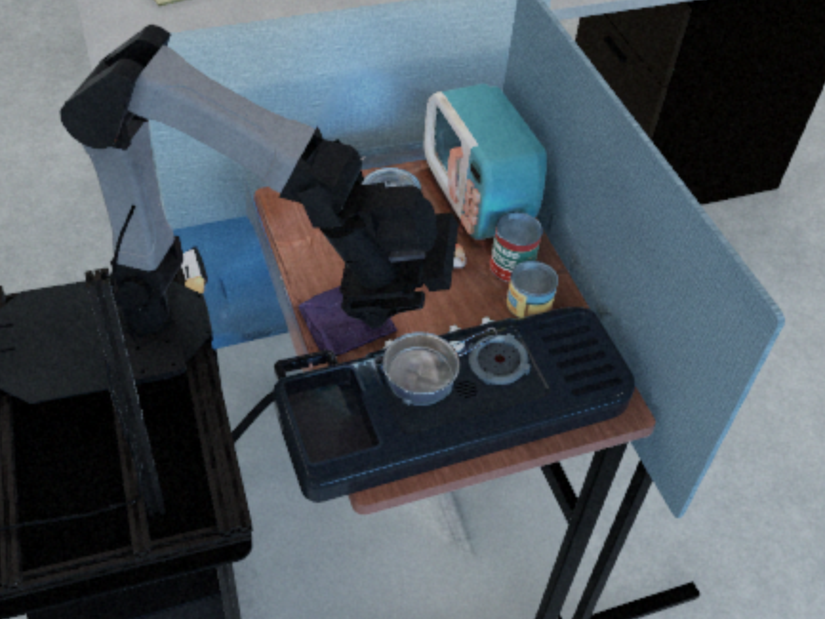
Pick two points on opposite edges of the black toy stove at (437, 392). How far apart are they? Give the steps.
Real size ≈ 46.0 cm
Edges: (284, 436), (613, 342)
Size in the image = √((613 - 284)² + (436 - 342)²) = 342 px
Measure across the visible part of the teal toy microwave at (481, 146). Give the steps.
Real size ≈ 21.4 cm
Edges: (453, 89), (513, 211)
Size in the image = √((513 - 453)² + (211 - 89)²) = 136 px
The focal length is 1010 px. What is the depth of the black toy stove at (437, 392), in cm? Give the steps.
Depth = focal length × real size / size in the image = 1010 × 46.0 / 342 = 135.8 cm
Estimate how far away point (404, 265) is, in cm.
118.3
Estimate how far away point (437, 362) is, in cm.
131.7
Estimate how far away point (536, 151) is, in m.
1.459
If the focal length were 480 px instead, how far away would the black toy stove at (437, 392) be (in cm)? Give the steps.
Depth = focal length × real size / size in the image = 480 × 46.0 / 342 = 64.6 cm
